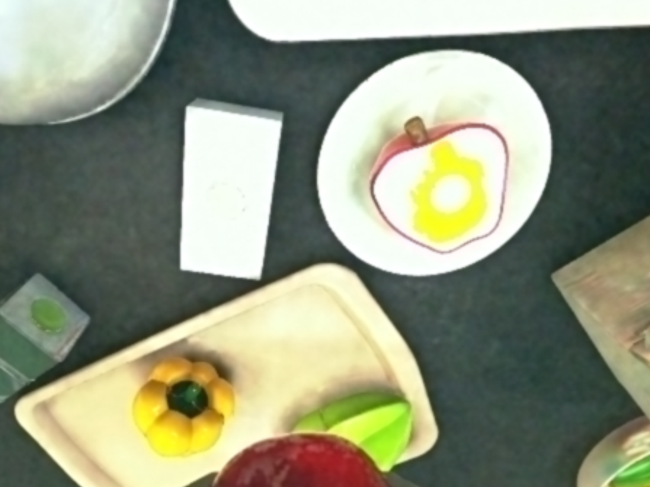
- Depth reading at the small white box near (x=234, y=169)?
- 0.182 m.
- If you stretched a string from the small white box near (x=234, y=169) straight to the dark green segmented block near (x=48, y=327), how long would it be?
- 0.121 m.
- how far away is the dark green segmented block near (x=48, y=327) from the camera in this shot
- 0.206 m.
